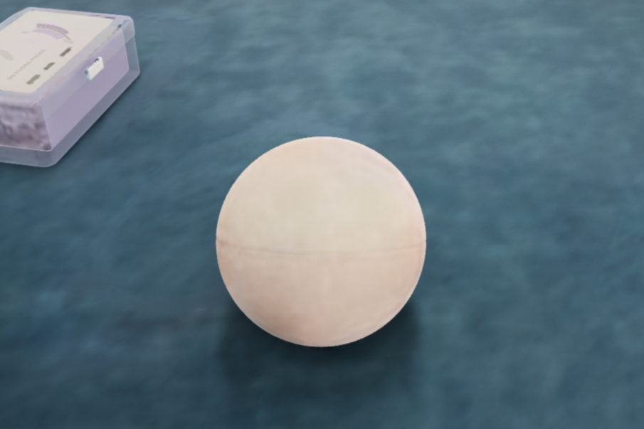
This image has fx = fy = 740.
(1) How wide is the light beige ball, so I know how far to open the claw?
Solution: 6 cm
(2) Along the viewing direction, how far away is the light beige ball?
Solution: 19 cm
